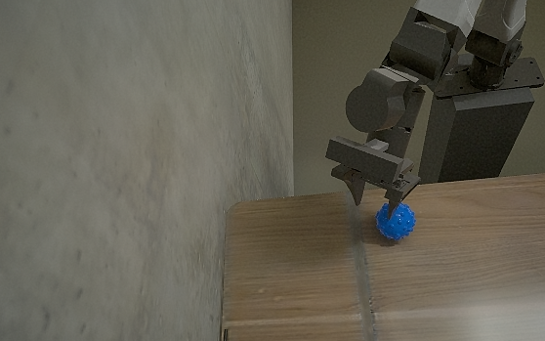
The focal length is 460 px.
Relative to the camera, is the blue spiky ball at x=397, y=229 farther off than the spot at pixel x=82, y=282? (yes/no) yes
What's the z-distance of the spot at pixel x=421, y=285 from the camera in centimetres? 69.5 cm
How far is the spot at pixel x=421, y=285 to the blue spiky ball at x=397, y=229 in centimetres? 9.4 cm
